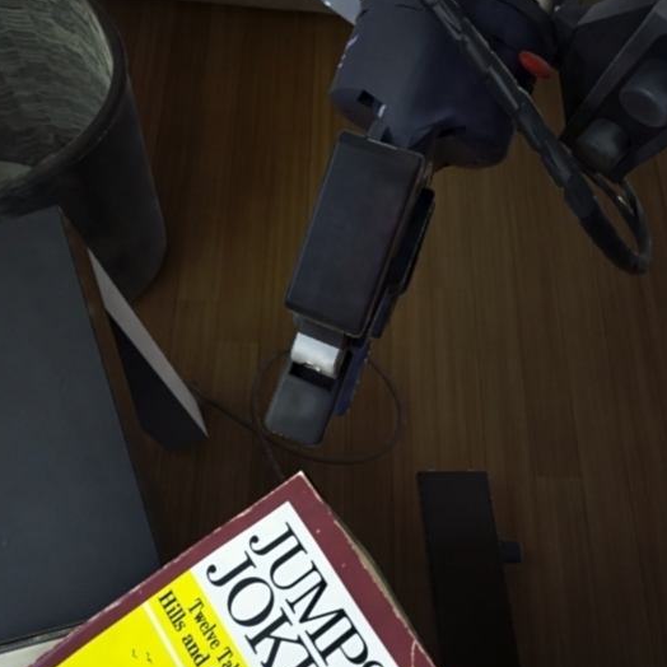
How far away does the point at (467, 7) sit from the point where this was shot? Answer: 21.4 centimetres
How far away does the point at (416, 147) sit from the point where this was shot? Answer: 21.7 centimetres
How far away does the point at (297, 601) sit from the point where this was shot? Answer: 27.7 centimetres
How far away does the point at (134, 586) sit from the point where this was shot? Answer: 30.9 centimetres
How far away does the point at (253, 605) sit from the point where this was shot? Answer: 27.6 centimetres
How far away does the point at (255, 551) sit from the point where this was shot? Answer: 28.4 centimetres
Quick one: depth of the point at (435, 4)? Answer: 19.3 centimetres
